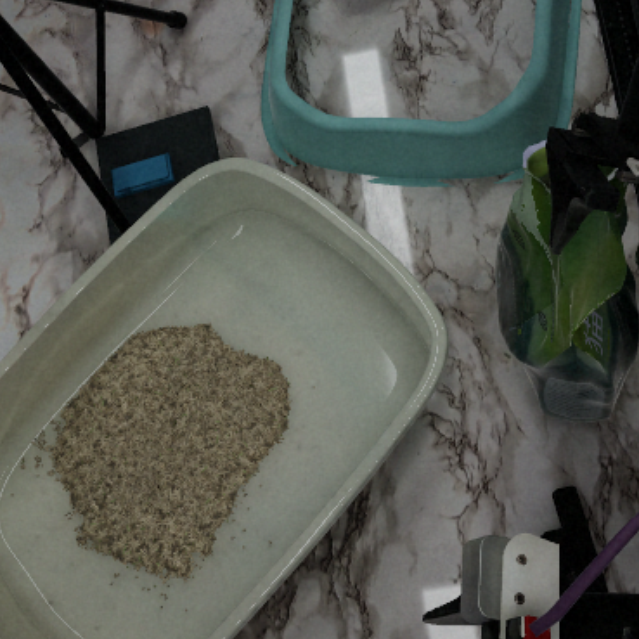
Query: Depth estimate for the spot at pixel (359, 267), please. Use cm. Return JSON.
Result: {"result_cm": 103.3}
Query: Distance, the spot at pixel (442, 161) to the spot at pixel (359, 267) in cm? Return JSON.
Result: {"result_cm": 13.5}
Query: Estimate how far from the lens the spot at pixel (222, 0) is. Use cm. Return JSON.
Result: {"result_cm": 119.2}
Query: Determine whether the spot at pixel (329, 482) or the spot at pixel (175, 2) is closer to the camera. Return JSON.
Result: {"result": "spot at pixel (329, 482)"}
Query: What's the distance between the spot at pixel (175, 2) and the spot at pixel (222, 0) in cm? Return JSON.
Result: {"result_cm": 5.6}
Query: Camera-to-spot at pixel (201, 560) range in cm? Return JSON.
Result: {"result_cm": 102.0}
